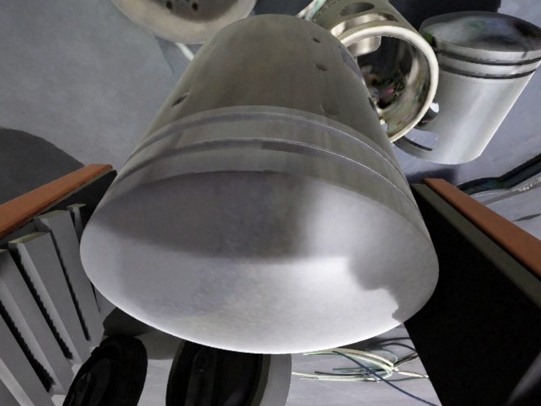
Question: Going by depth from the camera, is the spot at <260, 244> the nearer one relative to the spot at <271, 17>?
Answer: Yes

Question: Tell me the distance from the camera to the silver piston located at <337, 244>.
Answer: Depth: 0.032 m.

Question: From the camera's point of view, which is nearer: the spot at <314, 248> or the spot at <348, 351>?
Answer: That's the spot at <314, 248>.

Question: which of the spot at <114, 393> and the spot at <431, 373> does the camera see from farther away
Answer: I think the spot at <114, 393>.

Question: For the log: distance between the silver piston located at <337, 244> and the spot at <314, 248>?
Answer: Straight line: 0.003 m.

Question: is the spot at <308, 109> closer than 0.06 m to the camera
Answer: Yes

Question: How much is the distance from the spot at <114, 393> to the spot at <308, 109>?
Answer: Estimated: 0.578 m.

